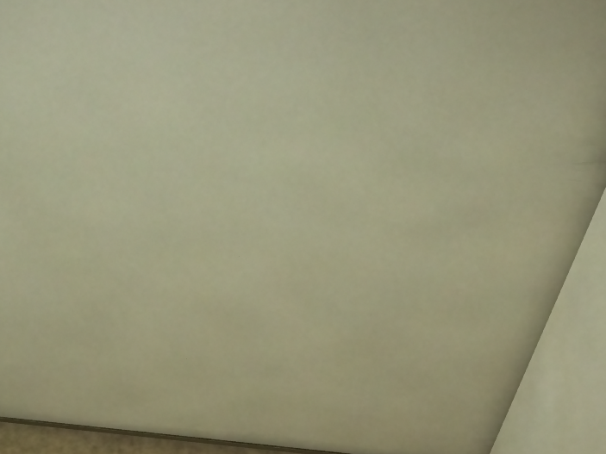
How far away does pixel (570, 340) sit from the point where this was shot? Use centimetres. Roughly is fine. The depth of pixel (570, 340) is 298 cm.
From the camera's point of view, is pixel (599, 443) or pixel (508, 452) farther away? For pixel (508, 452) versus pixel (599, 443), the deeper object is pixel (508, 452).
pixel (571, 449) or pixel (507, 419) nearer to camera Weighing pixel (571, 449) against pixel (507, 419) for camera distance, the nearer is pixel (571, 449).
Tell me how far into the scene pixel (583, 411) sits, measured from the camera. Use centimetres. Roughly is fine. Pixel (583, 411) is at a depth of 280 cm.
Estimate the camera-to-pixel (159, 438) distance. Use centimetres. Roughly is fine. In this image, the depth of pixel (159, 438) is roughly 380 cm.
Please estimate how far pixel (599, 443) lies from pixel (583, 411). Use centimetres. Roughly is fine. The 3D distance between pixel (599, 443) and pixel (583, 411) comes to 16 cm.
